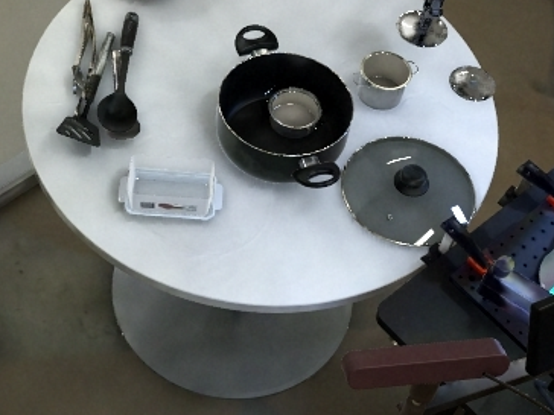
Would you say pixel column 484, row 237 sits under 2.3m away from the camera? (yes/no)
Yes.
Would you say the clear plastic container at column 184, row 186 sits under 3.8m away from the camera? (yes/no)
Yes.
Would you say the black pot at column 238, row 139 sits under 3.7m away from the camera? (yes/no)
Yes.
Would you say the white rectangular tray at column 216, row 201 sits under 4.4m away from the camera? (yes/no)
Yes.
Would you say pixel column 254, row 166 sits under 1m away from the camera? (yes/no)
No.
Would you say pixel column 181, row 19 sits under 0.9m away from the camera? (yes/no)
No.
